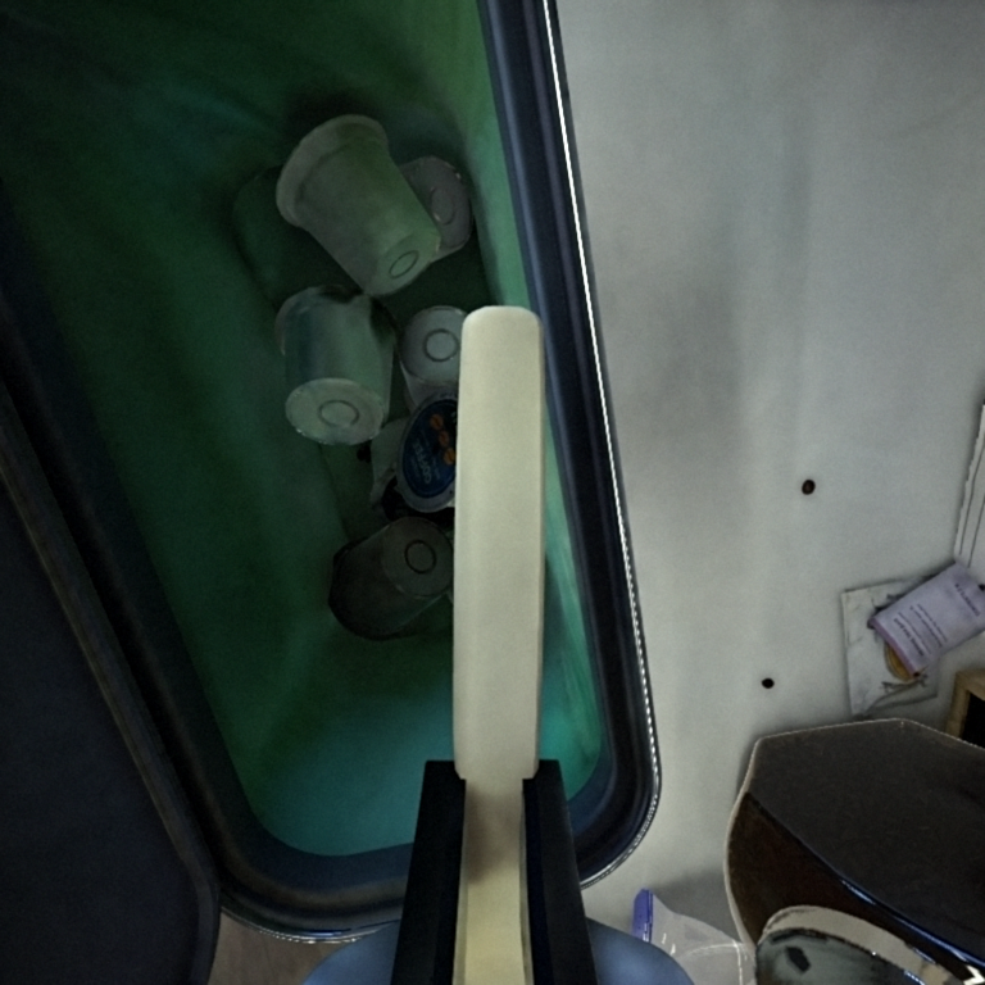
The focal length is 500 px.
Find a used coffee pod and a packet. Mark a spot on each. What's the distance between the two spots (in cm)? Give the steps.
Used coffee pod: pixel (318, 322), depth ≈ 18.5 cm
Packet: pixel (870, 667), depth ≈ 37.0 cm
Gap across the image ≈ 39.4 cm
Depth gap = 37.0 − 18.5 = 18.5 cm
Distance = √(gap across the image² + depth gap²) = √(39.4² + 18.5²) = 43.5 cm
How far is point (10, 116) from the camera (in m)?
0.110
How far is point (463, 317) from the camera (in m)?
0.214
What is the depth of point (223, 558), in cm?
14.5
